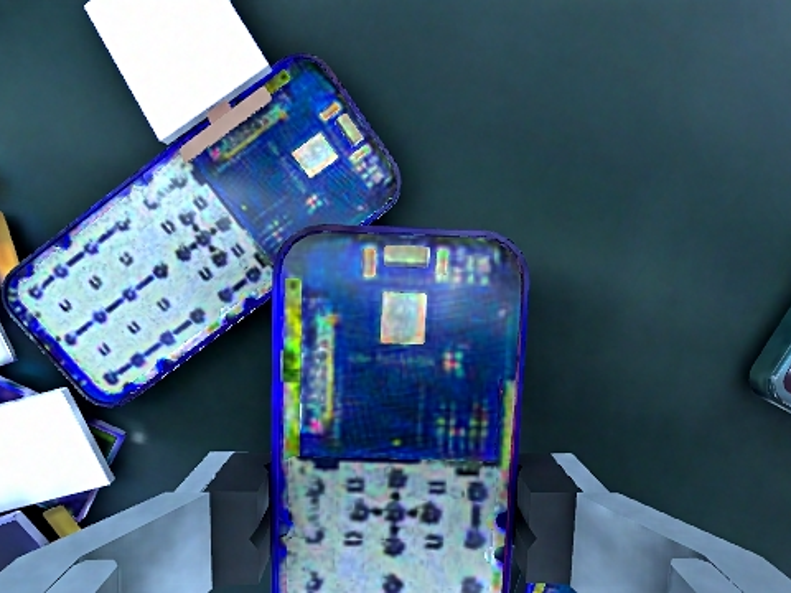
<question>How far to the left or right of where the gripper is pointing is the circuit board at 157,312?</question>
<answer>2.7 inches left</answer>
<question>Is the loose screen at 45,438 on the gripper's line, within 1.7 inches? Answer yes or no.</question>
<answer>No</answer>
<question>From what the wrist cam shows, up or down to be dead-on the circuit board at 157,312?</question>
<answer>Up</answer>
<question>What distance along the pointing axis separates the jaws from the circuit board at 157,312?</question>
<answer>1.2 inches</answer>
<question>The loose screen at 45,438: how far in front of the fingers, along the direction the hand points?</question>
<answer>1.3 inches</answer>
